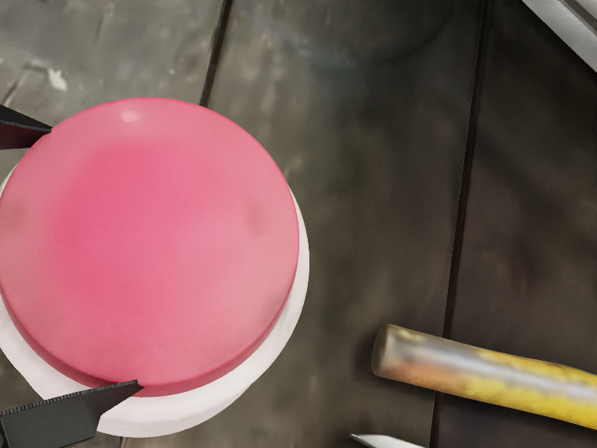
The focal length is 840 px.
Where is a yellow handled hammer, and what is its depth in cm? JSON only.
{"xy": [546, 388], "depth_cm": 41.0}
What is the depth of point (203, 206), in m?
0.274
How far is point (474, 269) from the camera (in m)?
0.452
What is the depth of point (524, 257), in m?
0.459
